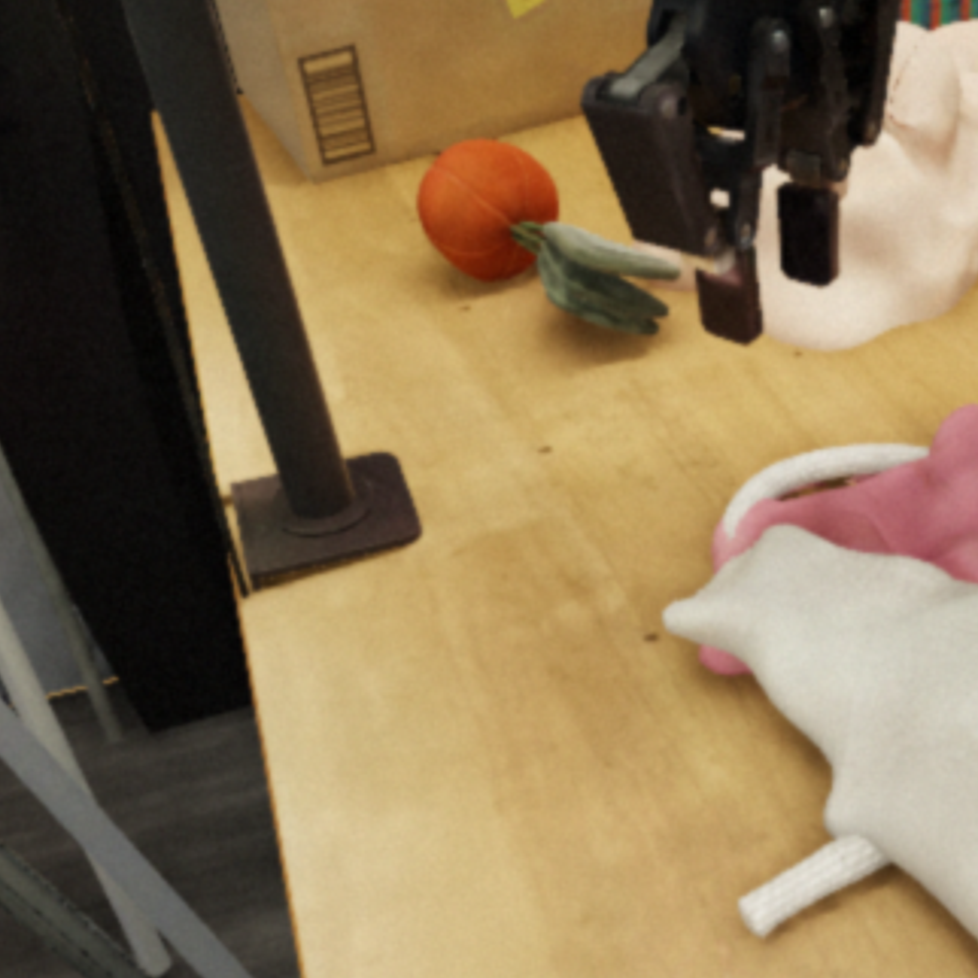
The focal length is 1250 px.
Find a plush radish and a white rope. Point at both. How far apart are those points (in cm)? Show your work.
Plush radish: pixel (487, 238), depth ~ 69.8 cm
White rope: pixel (818, 873), depth ~ 37.5 cm
Offset in the image plane ~ 27.9 cm
Depth offset = 69.8 - 37.5 = 32.3 cm
Distance = sqrt(offset in the image plane**2 + depth offset**2) = sqrt(27.9**2 + 32.3**2) = 42.7 cm
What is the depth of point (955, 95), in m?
0.661
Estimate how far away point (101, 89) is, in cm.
121.2
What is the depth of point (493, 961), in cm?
37.5
